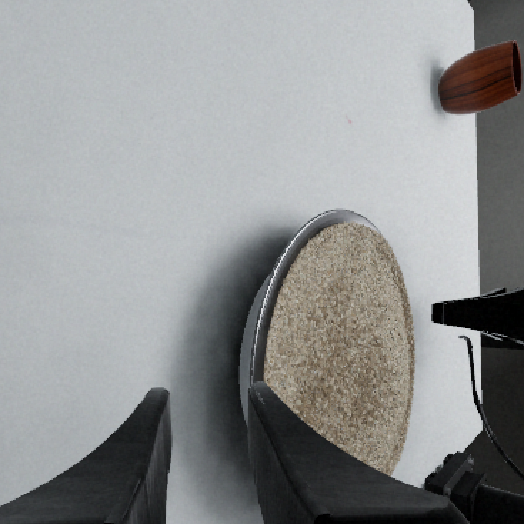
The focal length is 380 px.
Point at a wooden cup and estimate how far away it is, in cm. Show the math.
Pixel: (459, 93)
Edge pixels: (471, 51), (490, 108)
Size in the image = sqrt((490 - 471)^2 + (108 - 51)^2) = 60 px
Physical size: about 7.6 cm
Distance from the camera = focal length * physical size / size in the image = 380 * 7.6 / 60 = 48.1 cm
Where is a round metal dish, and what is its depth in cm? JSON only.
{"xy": [254, 357], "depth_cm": 21.1}
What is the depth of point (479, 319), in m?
0.379
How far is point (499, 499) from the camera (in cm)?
46.5
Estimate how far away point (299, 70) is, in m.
0.304
